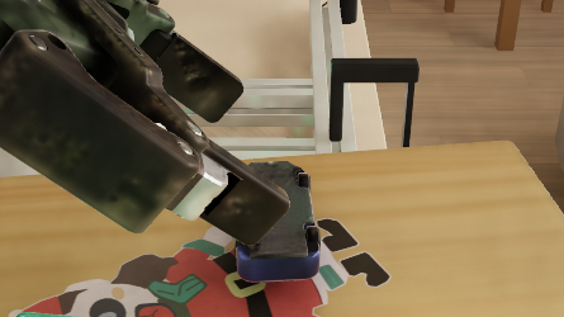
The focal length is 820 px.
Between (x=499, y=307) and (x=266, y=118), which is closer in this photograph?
(x=499, y=307)

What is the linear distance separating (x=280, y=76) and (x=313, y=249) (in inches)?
25.89

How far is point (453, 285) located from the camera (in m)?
0.324

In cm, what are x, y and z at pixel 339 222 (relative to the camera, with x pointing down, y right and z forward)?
(2.8, 2.5, 36.0)

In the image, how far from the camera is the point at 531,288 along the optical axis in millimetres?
323

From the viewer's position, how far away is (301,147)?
752 mm

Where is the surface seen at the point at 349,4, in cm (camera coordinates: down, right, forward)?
(-19.9, 8.7, 106.6)

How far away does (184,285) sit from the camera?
0.325m

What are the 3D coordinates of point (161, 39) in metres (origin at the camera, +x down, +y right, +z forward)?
(-0.047, -0.048, 0.327)

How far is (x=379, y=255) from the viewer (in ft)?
1.117

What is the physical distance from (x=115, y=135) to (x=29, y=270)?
5.68 inches

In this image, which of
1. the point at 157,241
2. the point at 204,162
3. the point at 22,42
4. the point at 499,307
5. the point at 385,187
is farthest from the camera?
the point at 385,187

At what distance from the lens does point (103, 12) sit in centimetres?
25.4

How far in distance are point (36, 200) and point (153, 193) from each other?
173mm

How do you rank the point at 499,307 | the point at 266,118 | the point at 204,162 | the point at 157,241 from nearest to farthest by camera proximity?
the point at 204,162 → the point at 499,307 → the point at 157,241 → the point at 266,118

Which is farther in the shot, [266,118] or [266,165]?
[266,118]

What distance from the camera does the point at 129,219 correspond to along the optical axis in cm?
22.4

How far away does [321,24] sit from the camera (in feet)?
3.235

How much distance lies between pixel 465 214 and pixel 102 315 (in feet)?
0.533

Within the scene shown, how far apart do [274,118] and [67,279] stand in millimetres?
534

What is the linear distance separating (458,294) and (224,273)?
0.304 ft

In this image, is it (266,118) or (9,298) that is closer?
(9,298)

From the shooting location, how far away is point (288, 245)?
12.20 inches
